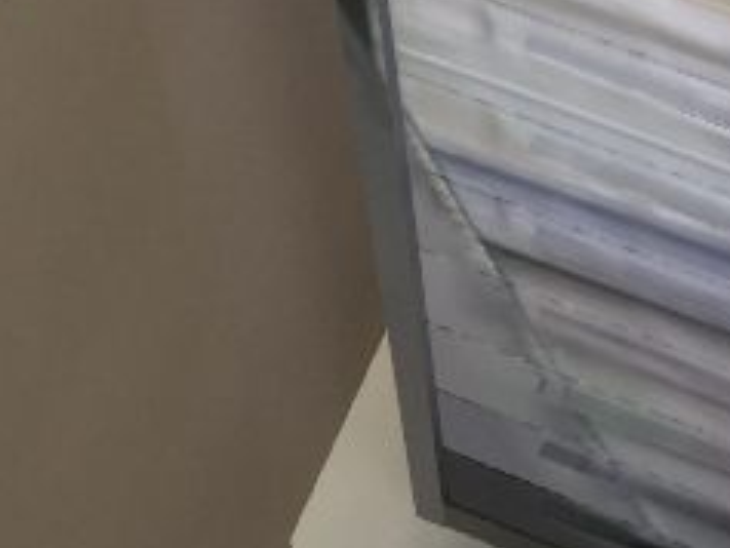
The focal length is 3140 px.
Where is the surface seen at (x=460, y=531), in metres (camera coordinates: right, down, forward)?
(0.054, 0.144, 1.770)

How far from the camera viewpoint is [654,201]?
121.4 cm

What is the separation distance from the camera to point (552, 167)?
1.249 m

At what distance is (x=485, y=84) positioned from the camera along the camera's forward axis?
1204mm

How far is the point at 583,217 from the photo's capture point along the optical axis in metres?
1.281

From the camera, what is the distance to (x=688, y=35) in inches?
42.97

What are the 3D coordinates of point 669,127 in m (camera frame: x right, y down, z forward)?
(0.113, -0.054, 1.167)

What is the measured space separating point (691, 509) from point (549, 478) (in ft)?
0.319

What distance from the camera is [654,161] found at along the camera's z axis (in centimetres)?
120.1

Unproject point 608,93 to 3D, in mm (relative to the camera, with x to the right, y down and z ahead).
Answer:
(90, -67, 1163)

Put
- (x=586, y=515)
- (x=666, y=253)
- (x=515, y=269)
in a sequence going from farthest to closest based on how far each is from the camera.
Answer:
(x=586, y=515) → (x=515, y=269) → (x=666, y=253)

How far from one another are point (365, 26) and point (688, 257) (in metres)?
0.174

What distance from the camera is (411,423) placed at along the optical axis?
162.6 centimetres

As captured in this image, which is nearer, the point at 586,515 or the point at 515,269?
the point at 515,269

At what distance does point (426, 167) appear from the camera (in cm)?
130.6

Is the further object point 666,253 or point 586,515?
point 586,515

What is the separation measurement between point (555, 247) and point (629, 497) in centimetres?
31.1

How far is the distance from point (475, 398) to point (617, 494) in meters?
0.096

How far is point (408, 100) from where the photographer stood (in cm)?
125.0

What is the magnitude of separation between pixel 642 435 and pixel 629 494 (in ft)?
0.393

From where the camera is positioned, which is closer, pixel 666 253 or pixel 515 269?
pixel 666 253

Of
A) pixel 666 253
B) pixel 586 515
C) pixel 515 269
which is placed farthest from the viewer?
pixel 586 515

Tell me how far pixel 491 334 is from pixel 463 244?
0.098 metres
